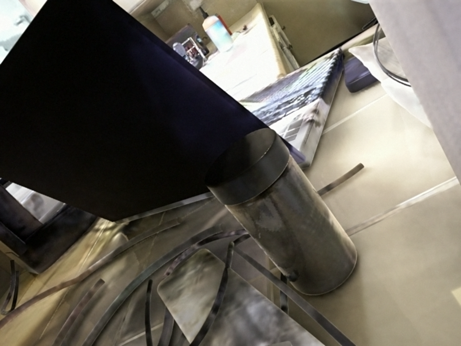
1. From this photo, how wide is the jar? Tell me briefly.
Roughly 43 millimetres.
2. From this photo, how wide is the soap bottle? Tell me briefly.
Roughly 67 millimetres.
3. Compute the depth of the cord at (154, 231) in camera coordinates. Tell me briefly.
The camera is 426 millimetres from the cord at (154, 231).
4. From this vantage point, how far off is the soap bottle? Tell me briefly.
I'd estimate 1384 millimetres.
